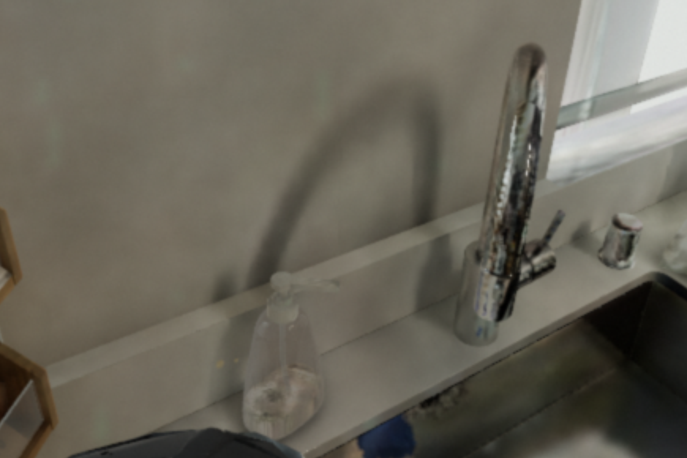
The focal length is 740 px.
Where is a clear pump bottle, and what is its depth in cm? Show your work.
Position in the image: (280, 387)
Endpoints: (246, 372), (321, 372)
Apparent size = 321 - 246 = 75 px
Real size ≈ 7.3 cm
Distance = focal length × real size / apparent size = 740 × 7.3 / 75 = 72.0 cm
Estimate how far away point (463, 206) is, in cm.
87.0
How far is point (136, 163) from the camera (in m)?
0.59
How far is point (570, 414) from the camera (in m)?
0.96
